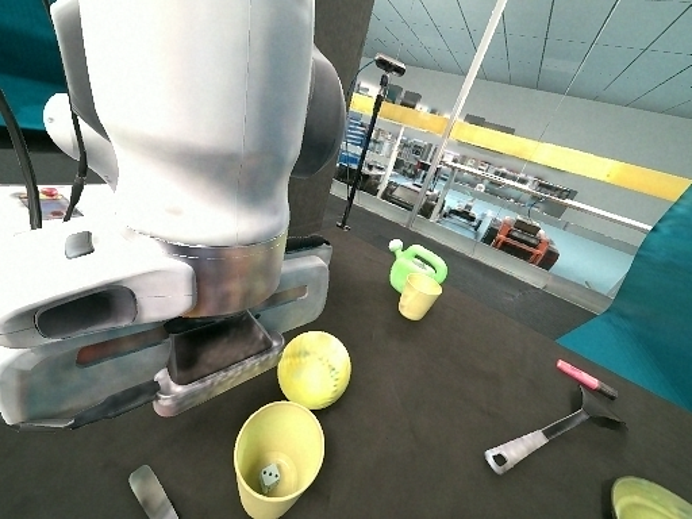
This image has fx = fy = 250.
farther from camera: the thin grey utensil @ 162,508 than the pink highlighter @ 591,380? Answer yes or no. No
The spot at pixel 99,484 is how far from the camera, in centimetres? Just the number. 22.9
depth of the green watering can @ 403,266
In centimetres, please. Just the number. 61.1
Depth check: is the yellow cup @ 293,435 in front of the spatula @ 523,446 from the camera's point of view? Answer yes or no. Yes
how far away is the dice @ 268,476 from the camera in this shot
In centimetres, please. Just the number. 24.9
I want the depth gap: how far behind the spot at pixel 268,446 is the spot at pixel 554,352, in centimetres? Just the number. 32.3
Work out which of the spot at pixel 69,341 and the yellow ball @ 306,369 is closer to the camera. spot at pixel 69,341
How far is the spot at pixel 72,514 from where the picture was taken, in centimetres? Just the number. 21.1
